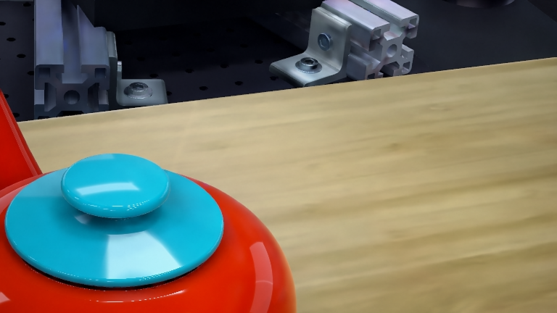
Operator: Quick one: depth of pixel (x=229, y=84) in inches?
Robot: around 37.2 inches
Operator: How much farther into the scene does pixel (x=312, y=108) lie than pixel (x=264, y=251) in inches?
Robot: around 9.6 inches
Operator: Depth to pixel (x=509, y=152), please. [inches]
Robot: around 23.5 inches
